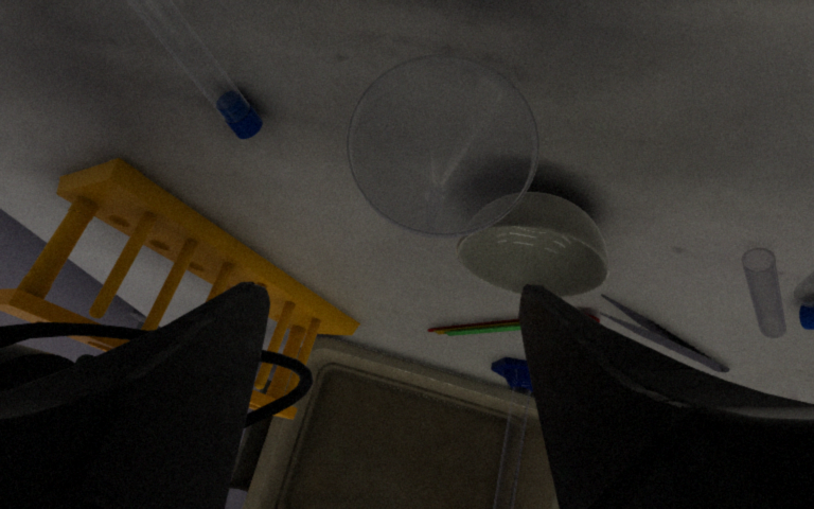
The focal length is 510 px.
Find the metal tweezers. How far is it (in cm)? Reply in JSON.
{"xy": [668, 337], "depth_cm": 31.5}
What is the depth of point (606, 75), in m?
0.16
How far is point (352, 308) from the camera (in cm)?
42.6
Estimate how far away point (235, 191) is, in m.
0.29
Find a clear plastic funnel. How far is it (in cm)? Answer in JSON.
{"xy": [422, 120], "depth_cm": 18.7}
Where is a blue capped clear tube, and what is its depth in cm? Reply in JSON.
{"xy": [232, 109], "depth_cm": 20.8}
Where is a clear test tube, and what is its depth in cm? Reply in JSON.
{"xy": [766, 311], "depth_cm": 23.8}
